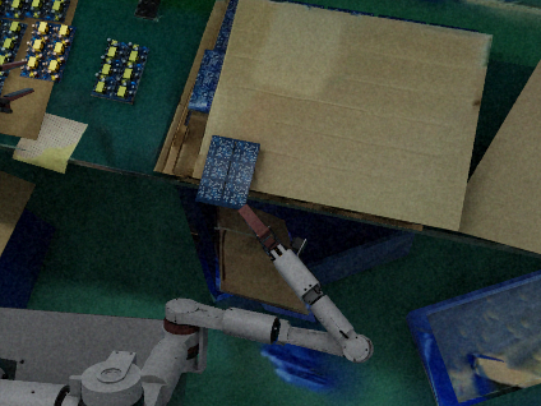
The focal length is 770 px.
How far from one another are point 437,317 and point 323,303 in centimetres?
91.3

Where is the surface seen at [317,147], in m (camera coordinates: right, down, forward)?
(0.090, -0.107, 1.490)

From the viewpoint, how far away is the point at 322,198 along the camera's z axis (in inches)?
57.56

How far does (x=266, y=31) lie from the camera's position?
1.57 m

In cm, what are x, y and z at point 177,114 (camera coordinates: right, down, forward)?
(-19.2, -18.4, 161.4)

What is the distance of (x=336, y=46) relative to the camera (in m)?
1.54

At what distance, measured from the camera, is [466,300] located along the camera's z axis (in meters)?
2.13

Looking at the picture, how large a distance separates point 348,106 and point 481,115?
286 mm

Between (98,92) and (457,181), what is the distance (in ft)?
2.54

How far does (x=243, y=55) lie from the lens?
61.35 inches

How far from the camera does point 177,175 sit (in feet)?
5.09

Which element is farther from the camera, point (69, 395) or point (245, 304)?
point (245, 304)

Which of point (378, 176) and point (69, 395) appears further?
point (378, 176)

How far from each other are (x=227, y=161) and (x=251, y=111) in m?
0.12

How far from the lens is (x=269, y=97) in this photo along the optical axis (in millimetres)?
1528

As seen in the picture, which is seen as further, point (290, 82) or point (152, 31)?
point (152, 31)

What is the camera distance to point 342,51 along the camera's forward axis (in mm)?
1538

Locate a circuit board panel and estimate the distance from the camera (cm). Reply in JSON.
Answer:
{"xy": [239, 165], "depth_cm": 147.4}
